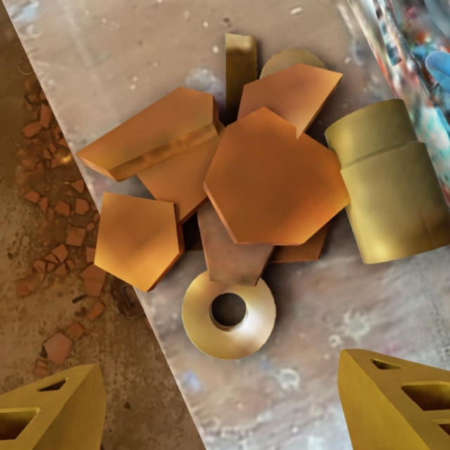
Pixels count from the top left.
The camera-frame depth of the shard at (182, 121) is 0.174 metres.
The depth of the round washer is 0.172 metres.
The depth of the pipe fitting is 0.155 metres.
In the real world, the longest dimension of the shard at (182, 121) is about 0.073 metres.
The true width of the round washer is 0.045 metres.
